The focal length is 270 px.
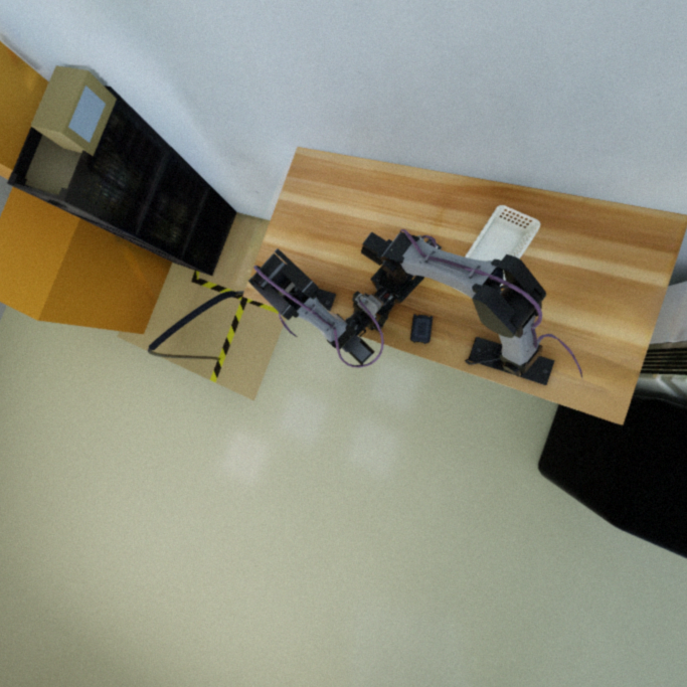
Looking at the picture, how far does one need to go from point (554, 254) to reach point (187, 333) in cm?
198.0

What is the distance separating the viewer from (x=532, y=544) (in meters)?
1.45

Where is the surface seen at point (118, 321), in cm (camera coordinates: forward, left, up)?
(166.1, 146.7, 14.9)

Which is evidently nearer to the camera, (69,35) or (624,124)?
(624,124)

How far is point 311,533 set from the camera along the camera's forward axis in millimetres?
1605

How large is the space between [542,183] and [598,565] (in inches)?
67.95

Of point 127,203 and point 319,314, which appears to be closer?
point 319,314

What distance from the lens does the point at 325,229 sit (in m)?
0.95

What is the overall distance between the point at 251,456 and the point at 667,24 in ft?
6.71

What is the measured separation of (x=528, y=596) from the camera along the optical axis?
1.44 meters

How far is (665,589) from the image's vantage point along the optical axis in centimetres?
136.7

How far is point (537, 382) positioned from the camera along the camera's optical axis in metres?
0.82

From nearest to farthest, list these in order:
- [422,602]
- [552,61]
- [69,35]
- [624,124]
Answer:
[552,61] < [624,124] < [69,35] < [422,602]

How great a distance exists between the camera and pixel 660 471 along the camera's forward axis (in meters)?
0.96

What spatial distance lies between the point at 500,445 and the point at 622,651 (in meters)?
0.97

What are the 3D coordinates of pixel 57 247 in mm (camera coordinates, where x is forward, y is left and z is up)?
(1284, 1474, 495)

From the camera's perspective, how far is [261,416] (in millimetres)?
1702
